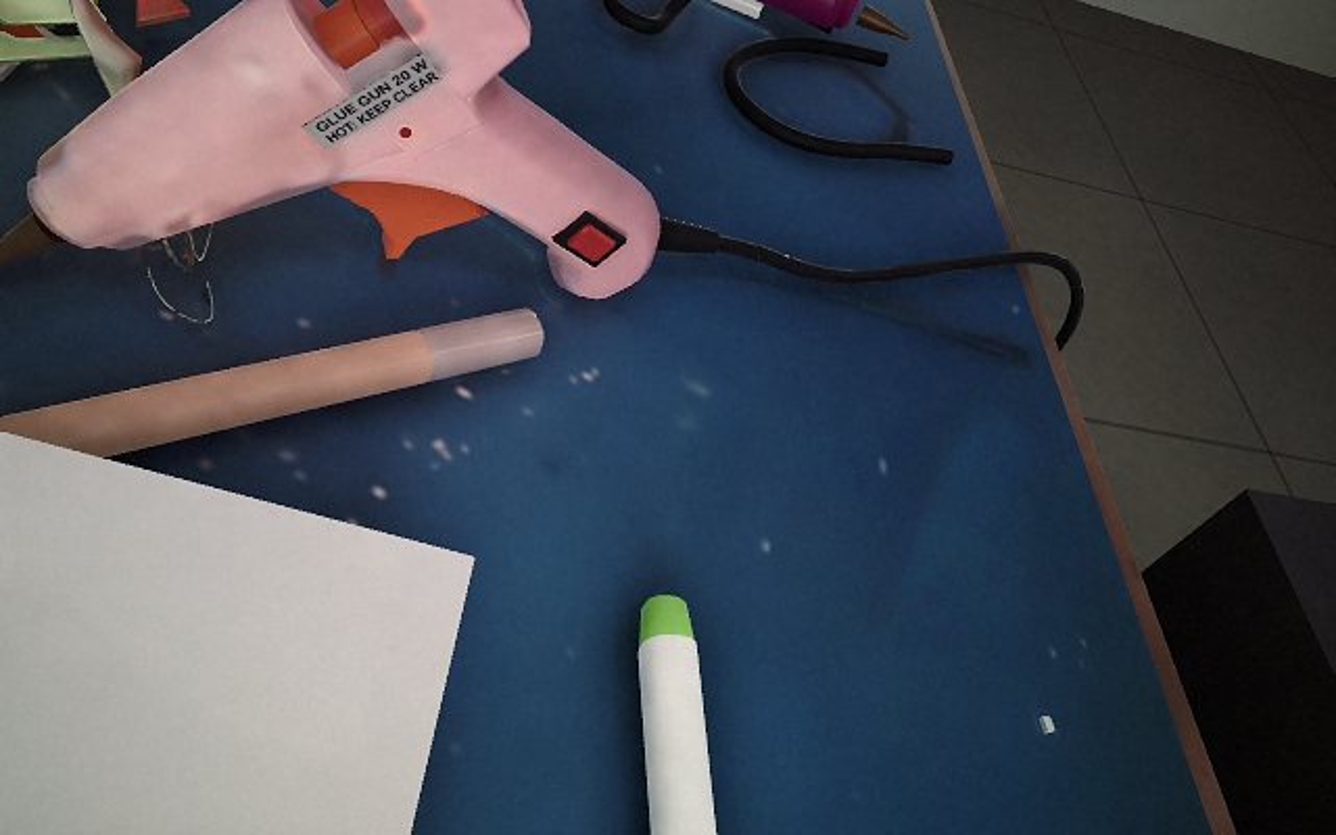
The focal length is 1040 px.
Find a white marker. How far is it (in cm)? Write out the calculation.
Location: (669, 675)
Edges: (643, 718), (703, 713)
Span in the image = √((703 - 643)² + (718 - 713)²) = 60 px
True span ≈ 1.1 cm
Distance from the camera = focal length · true span / span in the image = 1040 · 1.1 / 60 = 19.1 cm
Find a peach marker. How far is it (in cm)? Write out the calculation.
Location: (130, 431)
Edges: (212, 373), (223, 429)
Span in the image = √((223 - 212)² + (429 - 373)²) = 57 px
True span ≈ 1.2 cm
Distance from the camera = focal length · true span / span in the image = 1040 · 1.2 / 57 = 21.9 cm
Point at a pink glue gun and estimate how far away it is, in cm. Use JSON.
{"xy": [385, 128], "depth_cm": 20.4}
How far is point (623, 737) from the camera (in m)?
0.204
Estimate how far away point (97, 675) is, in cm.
15.0
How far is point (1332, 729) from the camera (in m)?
0.274
